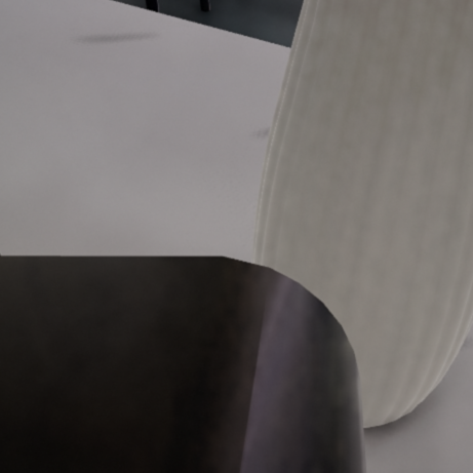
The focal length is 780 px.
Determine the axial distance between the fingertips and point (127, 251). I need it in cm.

26 centimetres.

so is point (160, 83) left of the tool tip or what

Yep.

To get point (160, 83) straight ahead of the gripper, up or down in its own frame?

Down.

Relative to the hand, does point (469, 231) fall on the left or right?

Right.

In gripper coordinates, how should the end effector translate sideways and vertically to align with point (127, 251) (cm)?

10 centimetres to the left, then 10 centimetres down.

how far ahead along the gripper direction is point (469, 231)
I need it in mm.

134 millimetres.

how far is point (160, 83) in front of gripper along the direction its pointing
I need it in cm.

40 centimetres.

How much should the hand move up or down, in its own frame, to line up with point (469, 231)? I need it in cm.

4 centimetres down.

